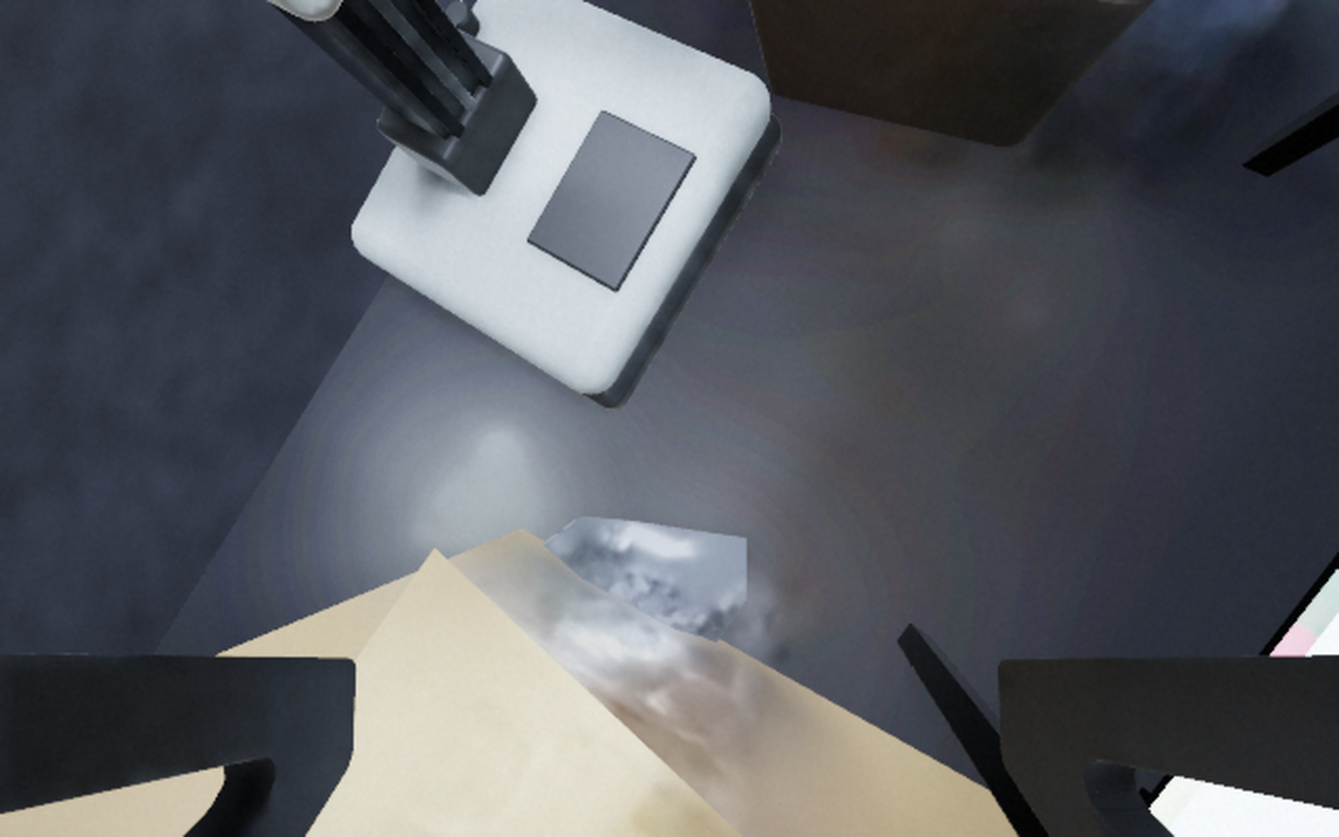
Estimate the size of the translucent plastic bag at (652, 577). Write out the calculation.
True size ≈ 26.8 cm
Edge pixels: (567, 565), (746, 592)
Apparent size = √((746 - 567)² + (592 - 565)²) = 181 px
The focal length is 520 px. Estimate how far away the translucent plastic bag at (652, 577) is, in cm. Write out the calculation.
Distance = focal length × true size / apparent size = 520 × 26.8 / 181 = 77.0 cm
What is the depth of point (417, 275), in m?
0.731
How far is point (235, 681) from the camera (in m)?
0.052
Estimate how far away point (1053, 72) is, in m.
0.593
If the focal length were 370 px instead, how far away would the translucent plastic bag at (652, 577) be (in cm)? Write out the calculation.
Distance = focal length × true size / apparent size = 370 × 26.8 / 181 = 54.8 cm
